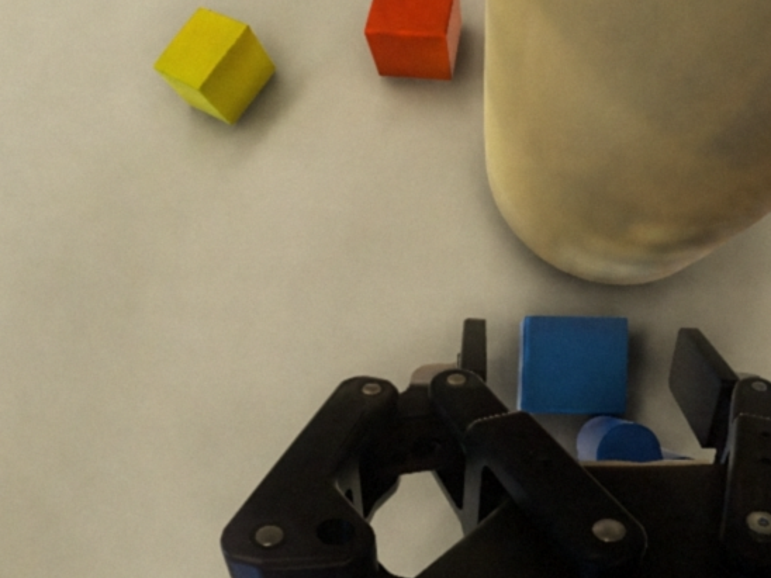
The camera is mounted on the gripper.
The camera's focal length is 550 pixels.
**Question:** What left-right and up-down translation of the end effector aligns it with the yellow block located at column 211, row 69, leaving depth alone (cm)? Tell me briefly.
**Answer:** That's 12.9 centimetres to the left and 9.0 centimetres up.

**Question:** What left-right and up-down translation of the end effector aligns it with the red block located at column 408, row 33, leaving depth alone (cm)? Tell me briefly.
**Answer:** That's 5.7 centimetres to the left and 9.8 centimetres up.

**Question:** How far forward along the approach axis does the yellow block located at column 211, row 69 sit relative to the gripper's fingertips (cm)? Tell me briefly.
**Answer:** 2.7 centimetres from the fingertips.

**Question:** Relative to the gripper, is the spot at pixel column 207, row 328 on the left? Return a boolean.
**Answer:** true

